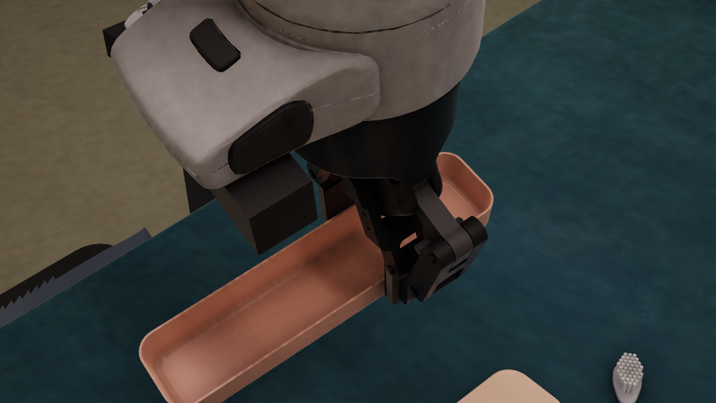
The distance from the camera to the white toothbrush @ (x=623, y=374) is 55.5 centimeters.
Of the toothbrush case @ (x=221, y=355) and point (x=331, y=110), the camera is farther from the toothbrush case @ (x=221, y=355).
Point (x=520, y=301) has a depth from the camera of 61.7 centimeters.
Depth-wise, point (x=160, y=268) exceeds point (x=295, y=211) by 31.8 centimeters.
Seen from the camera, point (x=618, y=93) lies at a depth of 80.1 centimeters.
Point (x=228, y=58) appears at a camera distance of 30.3 centimeters.
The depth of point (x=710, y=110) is 78.1 centimeters.
